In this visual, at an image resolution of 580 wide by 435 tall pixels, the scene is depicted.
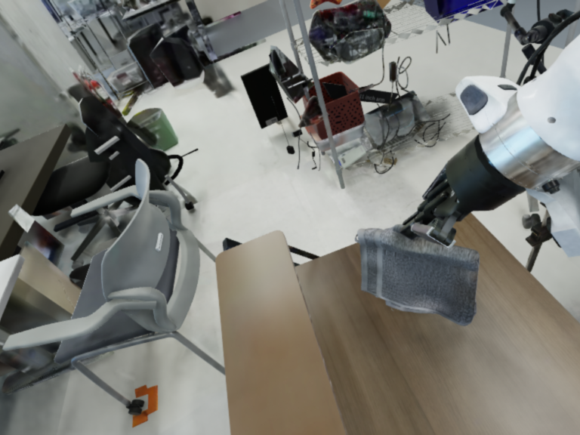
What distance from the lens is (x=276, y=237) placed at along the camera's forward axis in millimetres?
680

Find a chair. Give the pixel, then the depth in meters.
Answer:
(148, 252), 1.087 meters

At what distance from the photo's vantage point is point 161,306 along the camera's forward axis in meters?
1.010

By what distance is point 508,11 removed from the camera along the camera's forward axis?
2.288 ft

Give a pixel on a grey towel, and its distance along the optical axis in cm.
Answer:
(413, 285), 56.3 cm

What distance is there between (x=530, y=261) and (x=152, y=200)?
1198 mm

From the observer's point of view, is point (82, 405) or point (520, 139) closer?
point (520, 139)

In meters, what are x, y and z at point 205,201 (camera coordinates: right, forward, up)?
(-0.573, 2.323, 0.109)

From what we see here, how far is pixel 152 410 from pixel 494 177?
155.3 cm

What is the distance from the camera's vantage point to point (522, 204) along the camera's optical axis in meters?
1.559

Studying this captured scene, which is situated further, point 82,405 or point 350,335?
point 82,405

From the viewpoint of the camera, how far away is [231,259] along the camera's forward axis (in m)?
0.677

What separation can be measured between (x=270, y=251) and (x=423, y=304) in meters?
0.288

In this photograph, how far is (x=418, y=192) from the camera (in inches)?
71.07

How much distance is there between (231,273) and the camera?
65.1 cm

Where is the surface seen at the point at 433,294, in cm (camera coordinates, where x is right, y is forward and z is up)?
(23.4, 55.2, -12.5)

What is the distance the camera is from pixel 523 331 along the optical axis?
1.813 feet

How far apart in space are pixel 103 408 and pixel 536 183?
5.786ft

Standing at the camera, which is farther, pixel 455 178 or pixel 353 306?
pixel 353 306
